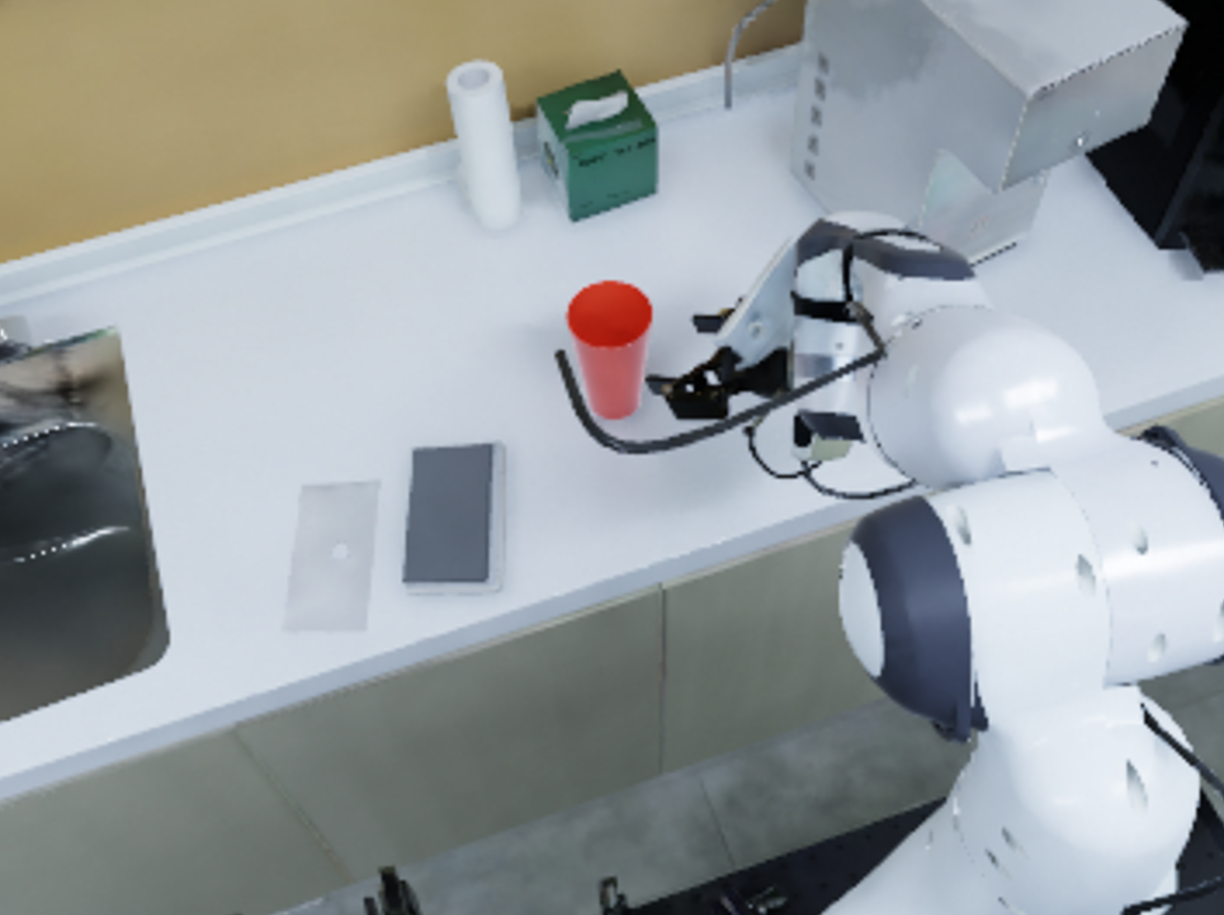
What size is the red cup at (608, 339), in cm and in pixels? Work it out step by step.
Actual size ~ 15.3 cm
Opposite edges: (608, 281), (608, 419)
Size in pixels = 419 - 281 = 138 px
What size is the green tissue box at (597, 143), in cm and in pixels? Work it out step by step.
Actual size ~ 15.1 cm
Opposite edges: (576, 83), (620, 204)
Size in pixels = sqrt((620 - 576)**2 + (204 - 83)**2) = 129 px
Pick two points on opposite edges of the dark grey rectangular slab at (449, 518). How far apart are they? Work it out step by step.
Actual size ~ 10.1 cm
Opposite edges: (406, 518), (505, 518)
Size in pixels = 505 - 406 = 99 px
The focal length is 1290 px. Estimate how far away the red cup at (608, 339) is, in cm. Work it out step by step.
Depth = focal length * actual size / size in pixels = 1290 * 15.3 / 138 = 143.0 cm
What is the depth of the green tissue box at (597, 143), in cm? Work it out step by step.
Depth = focal length * actual size / size in pixels = 1290 * 15.1 / 129 = 151.0 cm
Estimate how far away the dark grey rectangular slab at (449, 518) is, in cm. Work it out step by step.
Depth = focal length * actual size / size in pixels = 1290 * 10.1 / 99 = 131.6 cm
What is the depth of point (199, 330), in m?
1.507
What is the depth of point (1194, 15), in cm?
131.5
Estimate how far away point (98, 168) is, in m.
1.467
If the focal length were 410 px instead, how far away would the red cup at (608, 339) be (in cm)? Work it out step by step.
Depth = focal length * actual size / size in pixels = 410 * 15.3 / 138 = 45.5 cm
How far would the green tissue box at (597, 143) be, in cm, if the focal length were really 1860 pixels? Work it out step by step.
Depth = focal length * actual size / size in pixels = 1860 * 15.1 / 129 = 217.7 cm
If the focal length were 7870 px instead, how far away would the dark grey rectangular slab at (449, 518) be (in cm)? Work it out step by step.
Depth = focal length * actual size / size in pixels = 7870 * 10.1 / 99 = 802.9 cm
